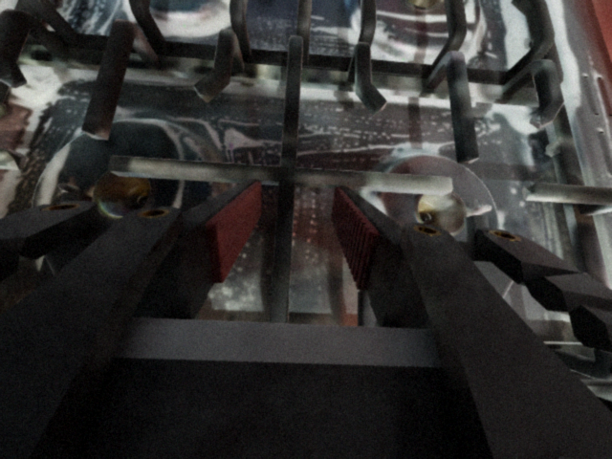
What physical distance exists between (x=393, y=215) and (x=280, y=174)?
0.321ft

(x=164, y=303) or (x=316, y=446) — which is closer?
(x=316, y=446)

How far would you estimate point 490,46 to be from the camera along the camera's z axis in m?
0.22

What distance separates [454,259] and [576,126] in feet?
0.94

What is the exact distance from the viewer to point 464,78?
0.481 feet

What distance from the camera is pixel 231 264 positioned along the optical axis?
0.242 ft

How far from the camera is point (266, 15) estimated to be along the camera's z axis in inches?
8.34

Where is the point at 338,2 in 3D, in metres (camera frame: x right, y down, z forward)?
(0.035, -0.249, 0.221)

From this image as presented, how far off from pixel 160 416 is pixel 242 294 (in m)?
0.15

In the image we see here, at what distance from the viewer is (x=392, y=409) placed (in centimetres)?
1.8

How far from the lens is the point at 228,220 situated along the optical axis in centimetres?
6.7

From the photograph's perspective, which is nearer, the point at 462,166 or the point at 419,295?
the point at 419,295

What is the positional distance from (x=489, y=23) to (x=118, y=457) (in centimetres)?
39.5

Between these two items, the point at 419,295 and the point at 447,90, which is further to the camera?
the point at 447,90

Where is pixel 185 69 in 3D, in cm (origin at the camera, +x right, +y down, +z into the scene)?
(-10.3, -13.6, 17.1)

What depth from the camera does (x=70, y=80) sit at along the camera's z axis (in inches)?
7.26

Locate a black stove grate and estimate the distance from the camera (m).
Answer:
(587,199), 0.134 m

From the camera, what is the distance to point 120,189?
0.555 feet
